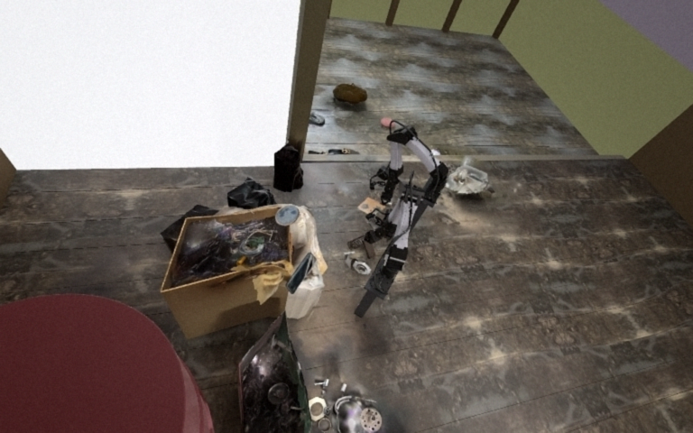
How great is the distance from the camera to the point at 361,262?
2.039 meters

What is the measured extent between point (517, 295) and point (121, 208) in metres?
2.362

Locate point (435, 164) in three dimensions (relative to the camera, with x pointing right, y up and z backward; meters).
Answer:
(0.442, 0.258, -1.744)

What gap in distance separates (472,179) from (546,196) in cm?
76.3

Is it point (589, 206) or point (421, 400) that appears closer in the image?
point (421, 400)

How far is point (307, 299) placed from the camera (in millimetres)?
1561

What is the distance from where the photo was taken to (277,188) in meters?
2.241

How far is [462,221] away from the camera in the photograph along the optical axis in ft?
7.981

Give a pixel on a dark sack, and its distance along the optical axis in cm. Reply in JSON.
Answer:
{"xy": [282, 179], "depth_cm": 215.3}

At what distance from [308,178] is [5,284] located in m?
1.600

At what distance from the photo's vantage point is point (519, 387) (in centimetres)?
181.6

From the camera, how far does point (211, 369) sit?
1.560 m

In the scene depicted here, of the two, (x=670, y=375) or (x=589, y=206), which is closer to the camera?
(x=670, y=375)

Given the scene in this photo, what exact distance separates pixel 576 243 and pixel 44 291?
3193 mm

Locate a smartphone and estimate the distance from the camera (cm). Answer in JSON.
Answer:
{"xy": [306, 264], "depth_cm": 143.1}

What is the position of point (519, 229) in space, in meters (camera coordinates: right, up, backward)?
(1.234, -0.093, -2.506)

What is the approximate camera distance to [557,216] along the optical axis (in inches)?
105.62

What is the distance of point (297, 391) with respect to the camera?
145.0cm

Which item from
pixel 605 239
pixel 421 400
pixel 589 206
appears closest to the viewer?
pixel 421 400
